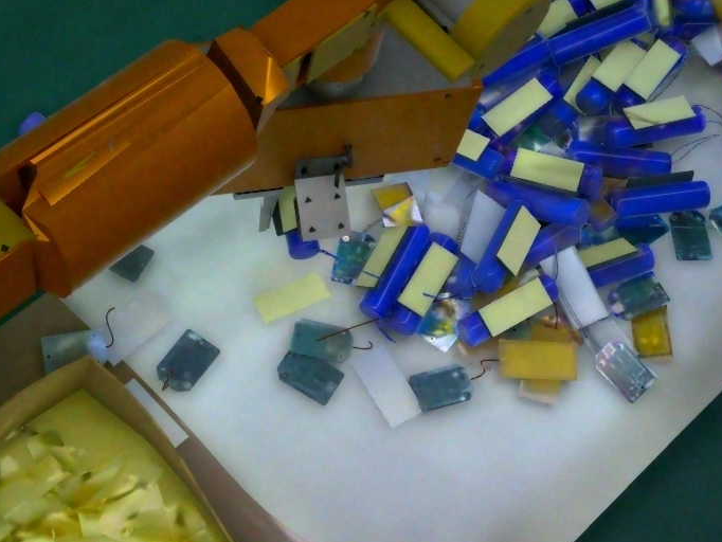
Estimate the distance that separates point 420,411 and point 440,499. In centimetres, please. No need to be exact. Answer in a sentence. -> Between point 420,411 and point 440,499, the distance is 5 centimeters.
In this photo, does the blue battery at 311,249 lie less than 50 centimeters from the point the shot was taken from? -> No
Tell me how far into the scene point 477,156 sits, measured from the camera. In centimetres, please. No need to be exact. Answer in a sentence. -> In camera coordinates, point 477,156 has a depth of 104 centimeters.
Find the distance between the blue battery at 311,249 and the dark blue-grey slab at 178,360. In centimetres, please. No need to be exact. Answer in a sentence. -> A string stretched from the blue battery at 311,249 to the dark blue-grey slab at 178,360 would measure 10 centimeters.
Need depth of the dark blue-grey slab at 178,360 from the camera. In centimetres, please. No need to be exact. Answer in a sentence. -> In camera coordinates, the dark blue-grey slab at 178,360 has a depth of 98 centimeters.
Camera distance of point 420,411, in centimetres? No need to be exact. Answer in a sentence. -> Point 420,411 lies at roughly 99 centimeters from the camera.
